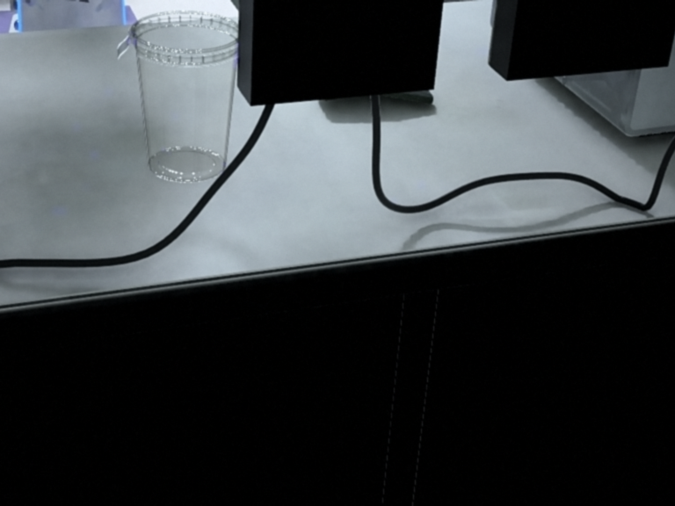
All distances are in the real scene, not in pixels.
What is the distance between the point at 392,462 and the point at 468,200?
254 millimetres

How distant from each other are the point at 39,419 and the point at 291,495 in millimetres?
257

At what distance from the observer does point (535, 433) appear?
1.24 m

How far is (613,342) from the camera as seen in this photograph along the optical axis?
120.9 centimetres

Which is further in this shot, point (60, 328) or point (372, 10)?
point (60, 328)

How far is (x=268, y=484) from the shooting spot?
1.15m

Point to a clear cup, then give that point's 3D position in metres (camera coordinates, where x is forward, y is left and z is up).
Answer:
(171, 54), at (1.079, 0.140, 0.168)

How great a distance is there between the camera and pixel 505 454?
1236mm

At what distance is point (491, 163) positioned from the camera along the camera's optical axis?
4.037 ft

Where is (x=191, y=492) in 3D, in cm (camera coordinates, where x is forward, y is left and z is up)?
(112.3, 12.9, -21.1)

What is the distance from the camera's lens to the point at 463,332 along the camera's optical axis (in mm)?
1138

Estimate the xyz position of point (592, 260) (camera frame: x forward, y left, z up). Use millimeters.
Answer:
(1139, -227, -7)

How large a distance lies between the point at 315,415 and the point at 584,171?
0.35 meters

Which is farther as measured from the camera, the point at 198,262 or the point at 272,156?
the point at 272,156

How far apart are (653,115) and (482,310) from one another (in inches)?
11.67

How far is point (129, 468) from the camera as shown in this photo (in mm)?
1086

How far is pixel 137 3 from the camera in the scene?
2074mm

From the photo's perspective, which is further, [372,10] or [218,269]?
[218,269]
